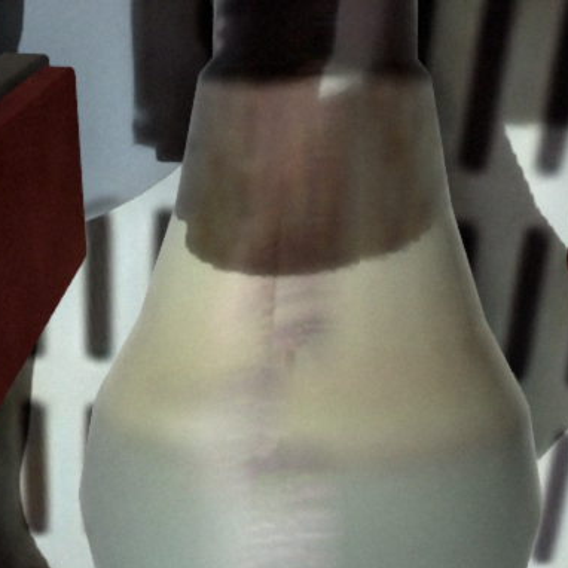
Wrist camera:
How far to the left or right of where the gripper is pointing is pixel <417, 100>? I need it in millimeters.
10 millimeters to the right or so.
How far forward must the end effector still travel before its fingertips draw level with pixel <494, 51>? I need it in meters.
Pixel <494, 51> is 0.033 meters ahead.
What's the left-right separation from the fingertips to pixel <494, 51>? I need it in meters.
Approximately 0.023 meters to the right.
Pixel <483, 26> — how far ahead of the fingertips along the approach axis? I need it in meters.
Around 0.034 meters forward.
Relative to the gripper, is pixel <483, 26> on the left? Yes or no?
no
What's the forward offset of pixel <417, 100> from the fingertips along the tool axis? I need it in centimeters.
Still 0.7 centimeters.
